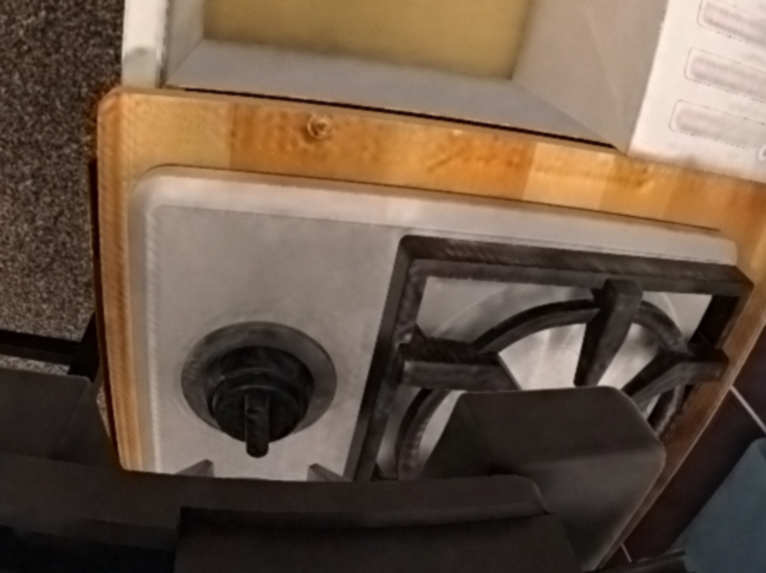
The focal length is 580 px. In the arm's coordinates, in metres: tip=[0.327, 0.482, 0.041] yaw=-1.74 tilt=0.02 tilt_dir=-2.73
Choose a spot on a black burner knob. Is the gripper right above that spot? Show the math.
Black burner knob: pixel (265, 403)
Spot straight below the gripper: (260, 445)
Error right in the picture ≈ 0.000 m
Error up in the picture ≈ 0.015 m
Picture right, in the arm's axes = (cos(yaw), sin(yaw)) = (cos(-1.74), sin(-1.74)) = (-0.168, -0.986)
Picture up, in the arm's axes = (-sin(yaw), cos(yaw)) = (0.986, -0.168)
Move = error right * picture right + error up * picture up = 0.000 * (-0.168, -0.986) + 0.015 * (0.986, -0.168) = (0.015, -0.003) m
Target = tip + move = (0.327, 0.482) + (0.015, -0.003) = (0.342, 0.479) m
Distance to move = sqrt(0.015^2 + (-0.003)^2) = 0.015 m
Lined up (within 0.02 m)? 0.015 < 0.02, so yes
